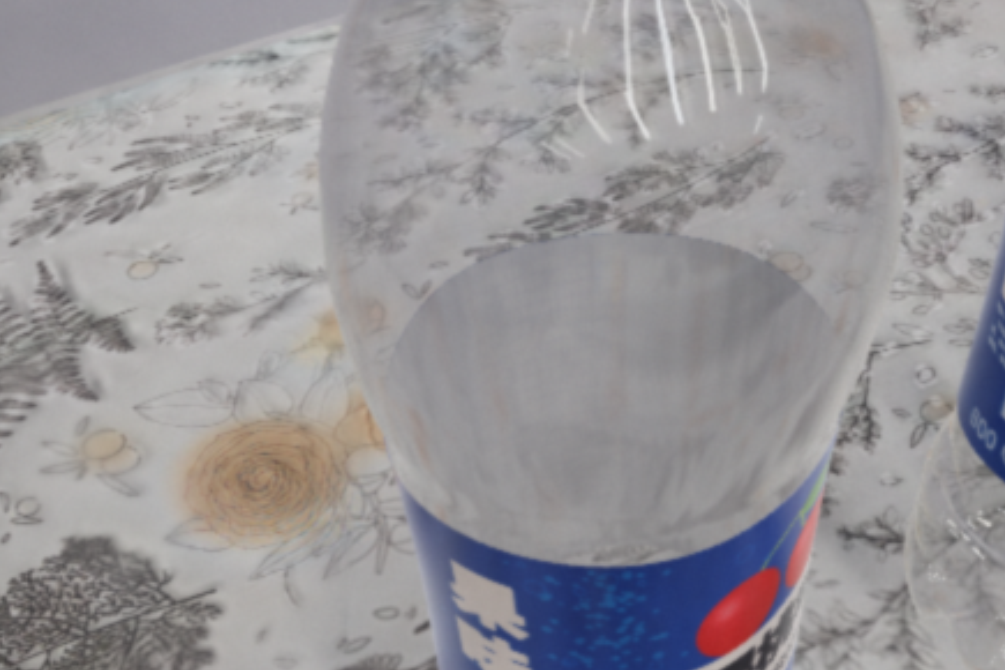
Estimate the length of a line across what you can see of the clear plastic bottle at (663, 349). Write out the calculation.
Real size: about 5.4 cm
Edge pixels: (344, 340), (866, 356)
Size in pixels = sqrt((866 - 344)^2 + (356 - 340)^2) = 522 px
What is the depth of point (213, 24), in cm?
50.2
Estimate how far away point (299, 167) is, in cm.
41.6
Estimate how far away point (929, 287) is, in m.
0.383
